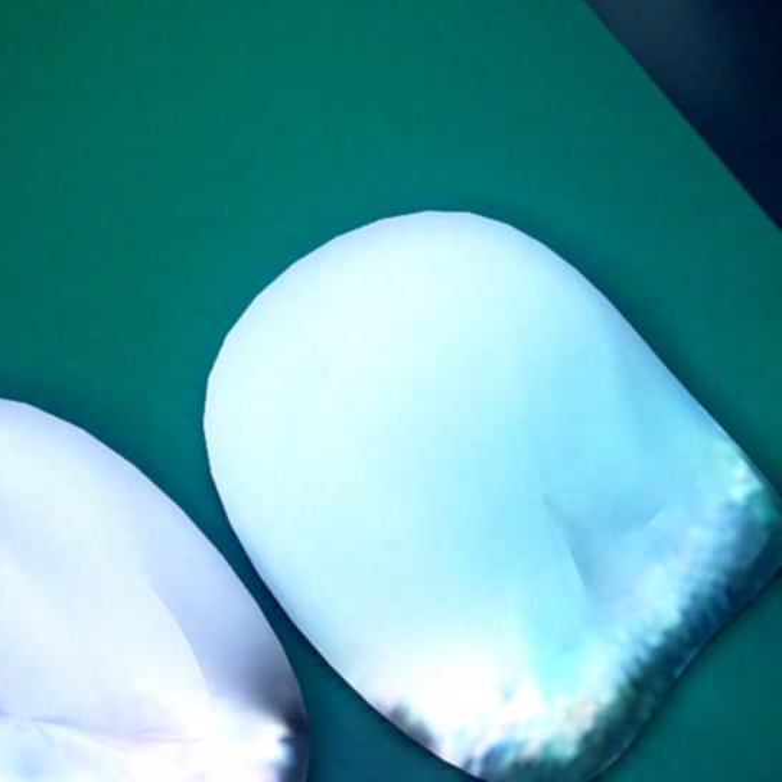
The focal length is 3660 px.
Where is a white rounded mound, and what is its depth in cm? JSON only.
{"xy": [491, 518], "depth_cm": 90.1}
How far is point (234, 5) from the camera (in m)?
1.008
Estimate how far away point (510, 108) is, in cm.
98.6
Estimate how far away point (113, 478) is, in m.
0.920
